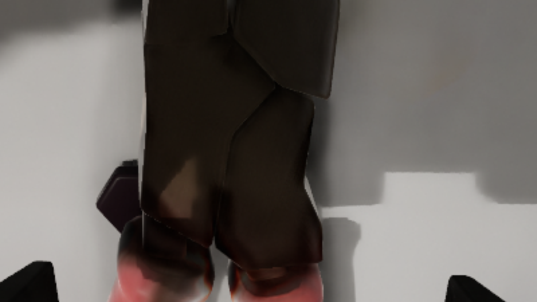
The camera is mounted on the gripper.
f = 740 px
* **left or right from the gripper to the point at 46,51:** left
* **the red handled pliers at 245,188 lateral position vs fingertips:** 0.001m to the left
* **the red handled pliers up/down from approach axis (gripper frame):** 0.011m up
* **end effector to the red handled pliers axial:** 0.016m
* **the point at 46,51 camera distance:** 0.131m
